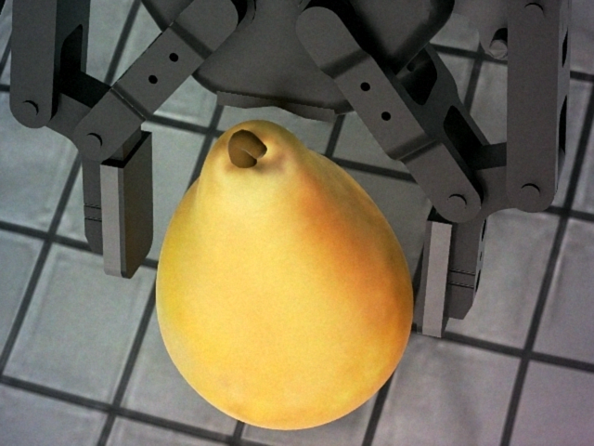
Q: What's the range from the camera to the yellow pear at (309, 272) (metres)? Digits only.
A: 0.400
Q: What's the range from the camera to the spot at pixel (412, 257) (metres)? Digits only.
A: 0.478
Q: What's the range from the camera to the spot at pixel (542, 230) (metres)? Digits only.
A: 0.474
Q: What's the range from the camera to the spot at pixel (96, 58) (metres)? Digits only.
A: 0.517
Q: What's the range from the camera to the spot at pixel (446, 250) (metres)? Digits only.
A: 0.407
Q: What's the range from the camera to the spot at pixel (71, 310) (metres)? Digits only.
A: 0.484
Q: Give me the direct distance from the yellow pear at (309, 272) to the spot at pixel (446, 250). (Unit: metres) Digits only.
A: 0.036
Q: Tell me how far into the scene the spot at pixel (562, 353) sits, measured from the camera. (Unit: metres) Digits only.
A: 0.455
